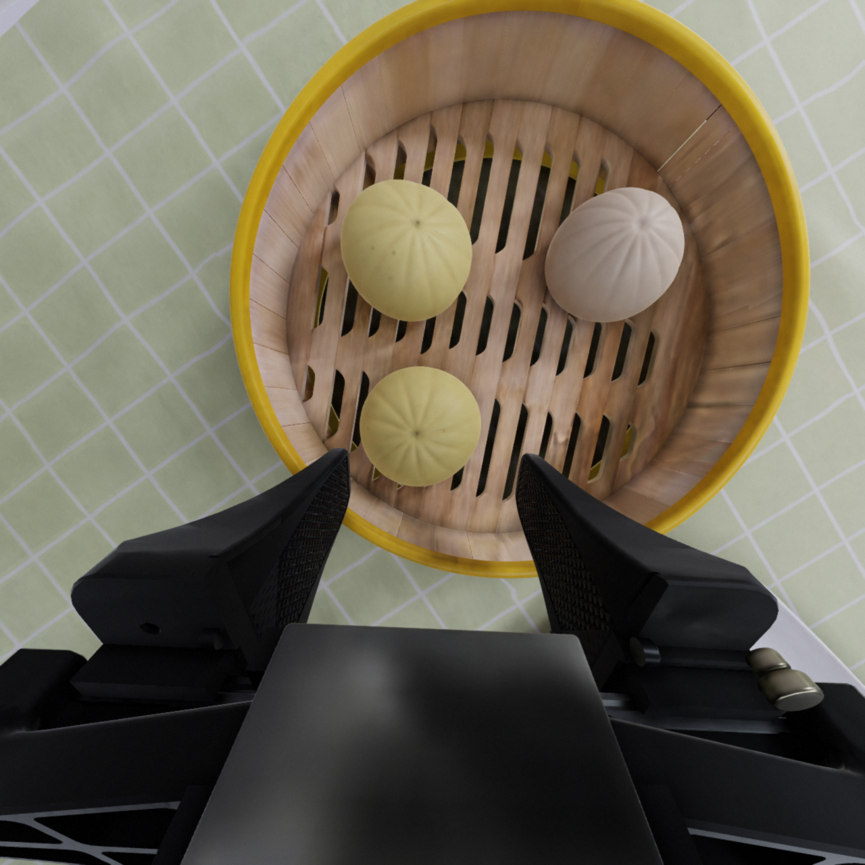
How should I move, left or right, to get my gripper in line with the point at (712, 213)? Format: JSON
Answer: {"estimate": "right"}
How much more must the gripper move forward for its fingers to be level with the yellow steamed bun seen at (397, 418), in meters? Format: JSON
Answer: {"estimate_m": 0.009}
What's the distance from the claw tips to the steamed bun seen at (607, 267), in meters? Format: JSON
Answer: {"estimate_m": 0.103}
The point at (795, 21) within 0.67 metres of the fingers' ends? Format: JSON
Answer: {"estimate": true}
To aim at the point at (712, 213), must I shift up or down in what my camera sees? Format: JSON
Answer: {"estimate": "up"}
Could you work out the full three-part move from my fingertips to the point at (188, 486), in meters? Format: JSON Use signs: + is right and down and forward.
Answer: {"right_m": -0.152, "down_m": 0.047, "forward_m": 0.045}
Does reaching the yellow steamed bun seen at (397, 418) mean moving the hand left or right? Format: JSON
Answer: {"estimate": "left"}
